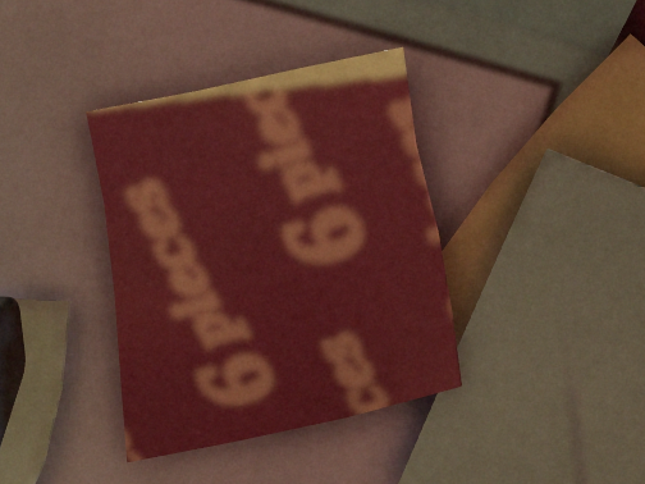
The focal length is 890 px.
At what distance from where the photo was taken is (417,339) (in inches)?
7.89

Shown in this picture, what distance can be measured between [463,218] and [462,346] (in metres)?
0.029

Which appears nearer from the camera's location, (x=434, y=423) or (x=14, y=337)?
(x=14, y=337)

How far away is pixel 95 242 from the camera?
20.2cm

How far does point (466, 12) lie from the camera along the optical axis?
0.191 m

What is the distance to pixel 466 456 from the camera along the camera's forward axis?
0.683ft

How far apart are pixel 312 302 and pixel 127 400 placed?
1.95 inches

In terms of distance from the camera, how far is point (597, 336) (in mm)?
201

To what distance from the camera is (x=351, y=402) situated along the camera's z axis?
20.4 centimetres

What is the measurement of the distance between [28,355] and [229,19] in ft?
0.292

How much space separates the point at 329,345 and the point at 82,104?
7.7cm

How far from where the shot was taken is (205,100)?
0.633ft

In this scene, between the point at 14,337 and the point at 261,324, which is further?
the point at 261,324

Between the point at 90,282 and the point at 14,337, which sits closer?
the point at 14,337

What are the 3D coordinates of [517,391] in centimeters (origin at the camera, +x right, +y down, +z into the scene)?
(4.5, 3.4, 20.4)

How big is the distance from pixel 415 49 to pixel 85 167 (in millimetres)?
78

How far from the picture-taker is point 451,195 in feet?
0.660

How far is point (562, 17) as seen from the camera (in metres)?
0.191

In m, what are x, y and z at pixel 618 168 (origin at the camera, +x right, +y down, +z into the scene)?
(0.065, -0.016, 0.198)

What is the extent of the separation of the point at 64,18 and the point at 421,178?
0.085 meters

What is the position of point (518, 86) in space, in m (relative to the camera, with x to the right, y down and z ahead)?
(0.043, -0.034, 0.196)
